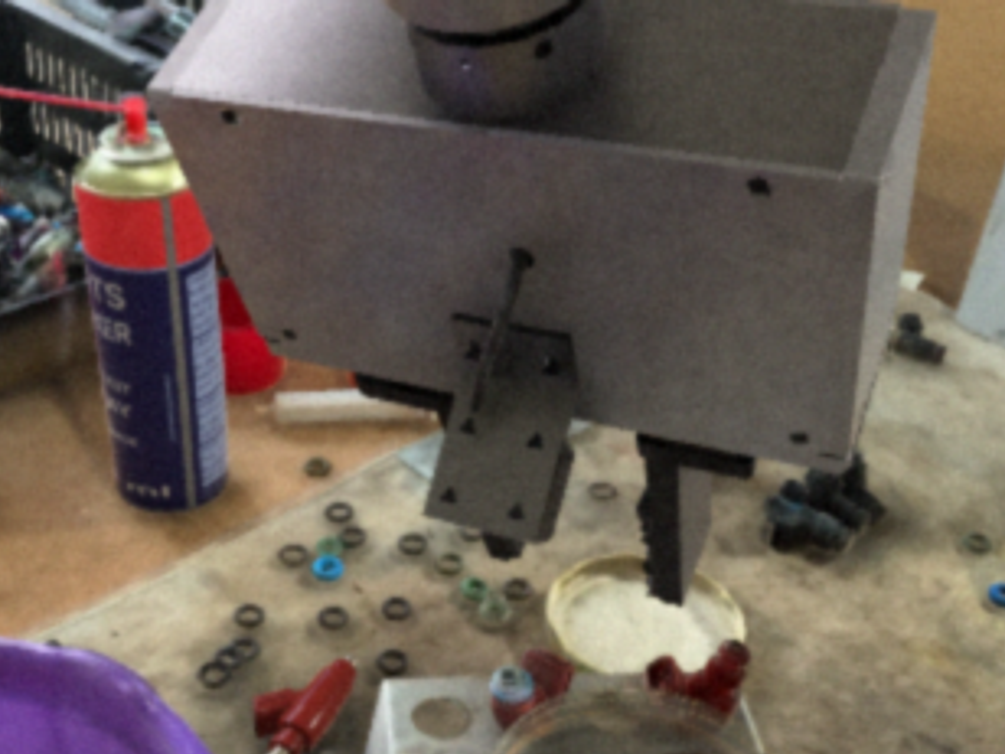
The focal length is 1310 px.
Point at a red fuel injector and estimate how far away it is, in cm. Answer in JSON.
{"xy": [308, 726], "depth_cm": 48.4}
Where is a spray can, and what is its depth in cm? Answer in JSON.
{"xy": [158, 471], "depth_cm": 59.3}
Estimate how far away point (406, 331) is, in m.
0.295
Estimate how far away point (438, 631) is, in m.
0.552
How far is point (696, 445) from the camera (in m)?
0.295
